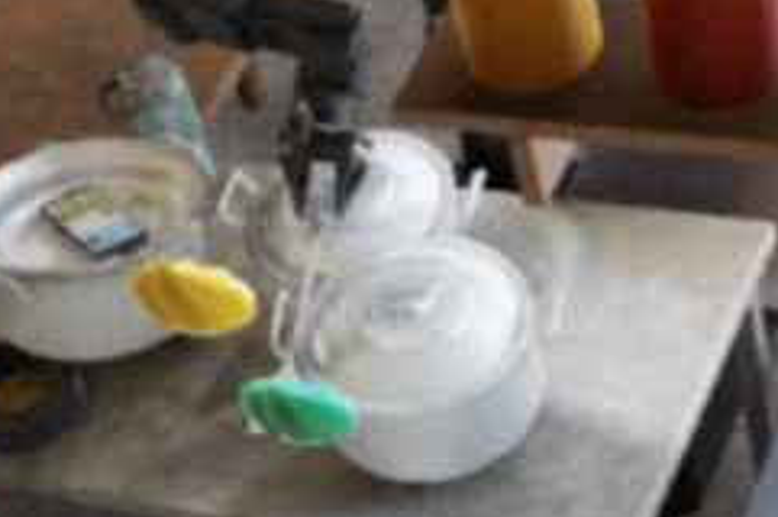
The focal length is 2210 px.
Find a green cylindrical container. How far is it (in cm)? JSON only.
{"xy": [150, 88], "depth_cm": 295.2}
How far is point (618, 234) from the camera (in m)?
2.78
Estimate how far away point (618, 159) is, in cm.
312.9
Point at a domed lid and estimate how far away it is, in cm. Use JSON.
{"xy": [398, 353], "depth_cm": 245.4}
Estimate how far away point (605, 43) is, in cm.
180.1
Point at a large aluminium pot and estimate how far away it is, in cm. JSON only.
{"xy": [450, 444], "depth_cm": 247.1}
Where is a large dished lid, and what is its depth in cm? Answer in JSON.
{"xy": [146, 182], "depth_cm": 293.8}
